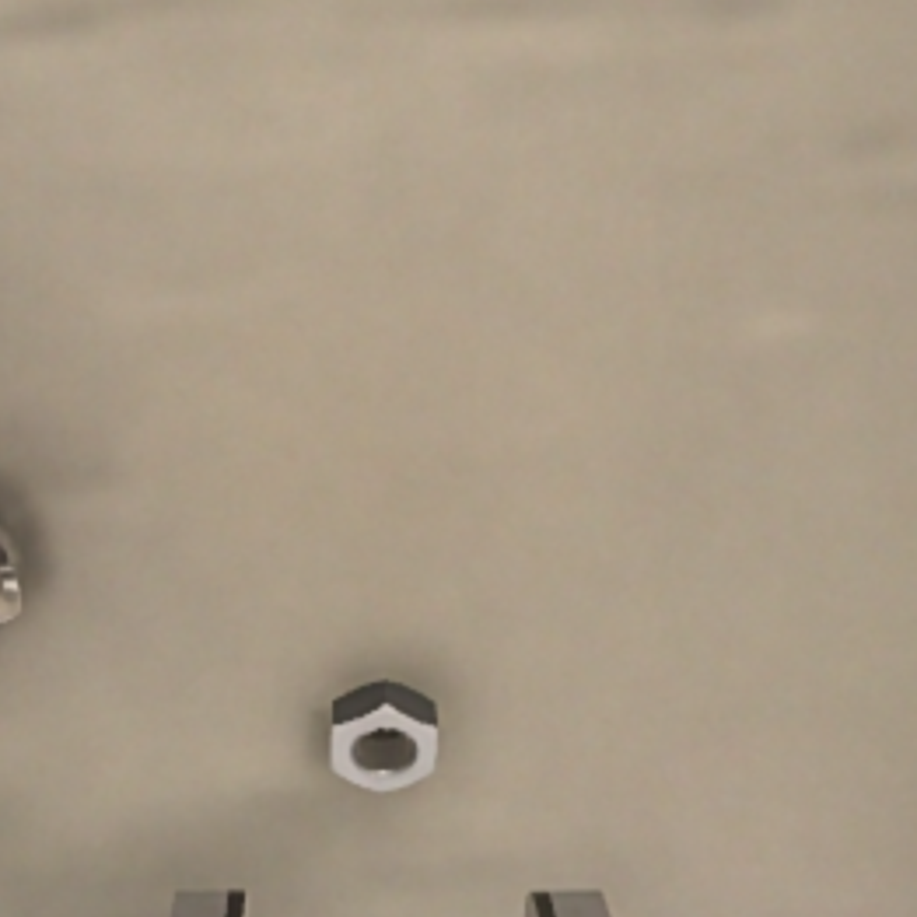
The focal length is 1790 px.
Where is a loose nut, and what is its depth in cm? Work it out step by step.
Location: (369, 754)
Edges: (332, 735), (436, 735)
Apparent size = 436 - 332 = 104 px
Actual size ≈ 1.2 cm
Depth = focal length × actual size / apparent size = 1790 × 1.2 / 104 = 20.7 cm
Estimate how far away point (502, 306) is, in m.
0.18
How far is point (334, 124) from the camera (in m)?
0.17
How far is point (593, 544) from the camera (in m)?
0.20
